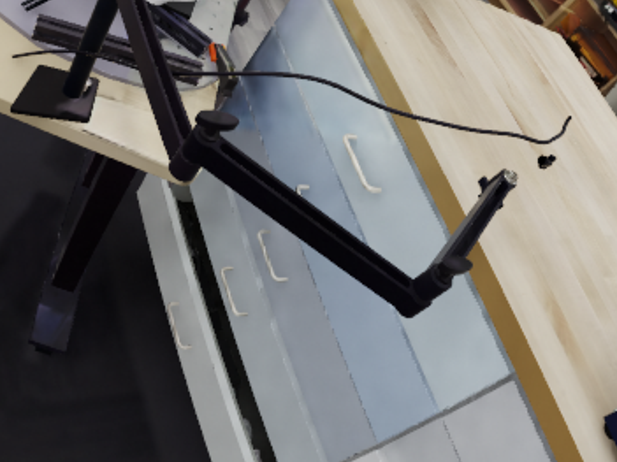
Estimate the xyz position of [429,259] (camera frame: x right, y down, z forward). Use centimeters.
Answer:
(16.6, 3.9, 86.3)

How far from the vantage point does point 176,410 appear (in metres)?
1.386

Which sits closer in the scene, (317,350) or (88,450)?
(317,350)

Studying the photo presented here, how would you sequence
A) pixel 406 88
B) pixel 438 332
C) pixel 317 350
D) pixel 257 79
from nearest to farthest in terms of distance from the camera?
pixel 438 332, pixel 406 88, pixel 317 350, pixel 257 79

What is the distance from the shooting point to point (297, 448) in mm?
1100

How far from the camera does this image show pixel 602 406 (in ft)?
2.427

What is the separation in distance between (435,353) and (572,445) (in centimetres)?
23.9

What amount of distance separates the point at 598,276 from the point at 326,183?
46.3cm

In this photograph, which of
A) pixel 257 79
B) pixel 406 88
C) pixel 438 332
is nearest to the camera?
pixel 438 332

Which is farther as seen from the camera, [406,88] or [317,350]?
[317,350]

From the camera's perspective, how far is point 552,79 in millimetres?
1295

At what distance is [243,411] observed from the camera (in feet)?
4.302

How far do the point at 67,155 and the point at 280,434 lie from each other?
0.937 metres

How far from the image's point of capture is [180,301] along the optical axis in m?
1.319

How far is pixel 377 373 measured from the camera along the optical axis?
0.944m

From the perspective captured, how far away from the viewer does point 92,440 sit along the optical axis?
1242mm

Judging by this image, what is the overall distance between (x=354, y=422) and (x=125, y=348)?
0.641 metres

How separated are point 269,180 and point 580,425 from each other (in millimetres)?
488

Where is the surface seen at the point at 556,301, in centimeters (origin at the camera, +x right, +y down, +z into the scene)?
(33.4, 9.7, 81.3)

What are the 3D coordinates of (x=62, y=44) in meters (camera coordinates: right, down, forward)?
(-0.319, -0.235, 0.754)

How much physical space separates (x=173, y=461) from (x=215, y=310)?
13.72 inches

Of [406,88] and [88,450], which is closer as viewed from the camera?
[406,88]

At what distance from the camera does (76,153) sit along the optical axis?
1618 mm
